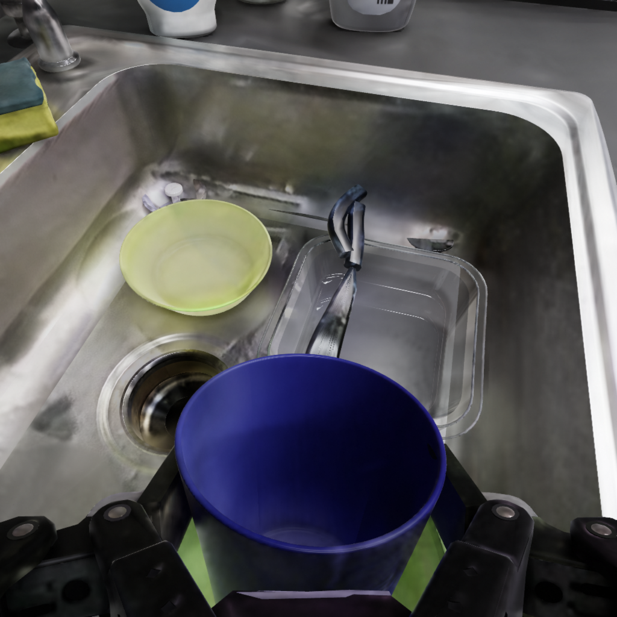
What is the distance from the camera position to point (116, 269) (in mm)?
411

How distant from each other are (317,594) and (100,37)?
1.596 ft

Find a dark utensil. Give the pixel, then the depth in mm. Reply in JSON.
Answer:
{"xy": [351, 245], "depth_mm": 340}

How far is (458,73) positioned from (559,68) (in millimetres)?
91

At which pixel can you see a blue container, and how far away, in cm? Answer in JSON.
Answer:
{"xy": [347, 493], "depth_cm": 19.1}

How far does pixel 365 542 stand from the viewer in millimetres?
106

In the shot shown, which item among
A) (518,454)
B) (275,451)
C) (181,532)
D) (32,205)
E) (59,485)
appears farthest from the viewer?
(32,205)

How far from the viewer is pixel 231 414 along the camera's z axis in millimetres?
167

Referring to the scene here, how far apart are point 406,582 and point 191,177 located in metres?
0.41

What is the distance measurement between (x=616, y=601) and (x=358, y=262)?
10.22 inches

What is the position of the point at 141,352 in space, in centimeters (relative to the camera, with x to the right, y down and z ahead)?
(-13.9, 3.7, 37.1)

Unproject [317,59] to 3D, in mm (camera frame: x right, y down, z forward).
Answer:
(8, -215, 384)

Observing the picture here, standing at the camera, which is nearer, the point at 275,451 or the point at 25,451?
the point at 275,451

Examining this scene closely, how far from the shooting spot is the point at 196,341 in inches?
14.90

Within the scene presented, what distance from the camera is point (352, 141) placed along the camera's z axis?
15.71 inches

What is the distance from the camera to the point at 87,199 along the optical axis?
1.267ft

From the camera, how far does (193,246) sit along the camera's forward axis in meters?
0.42

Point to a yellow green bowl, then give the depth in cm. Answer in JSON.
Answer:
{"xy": [190, 269], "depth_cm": 40.7}

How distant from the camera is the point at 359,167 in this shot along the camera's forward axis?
0.42 m

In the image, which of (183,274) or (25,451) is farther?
(183,274)
